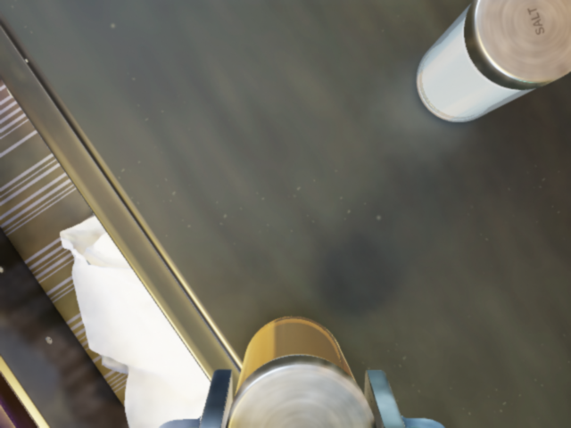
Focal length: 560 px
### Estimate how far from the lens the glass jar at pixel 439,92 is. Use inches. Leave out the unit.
10.3

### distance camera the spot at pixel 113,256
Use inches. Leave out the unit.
24.7

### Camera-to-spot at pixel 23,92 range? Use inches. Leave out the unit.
11.6

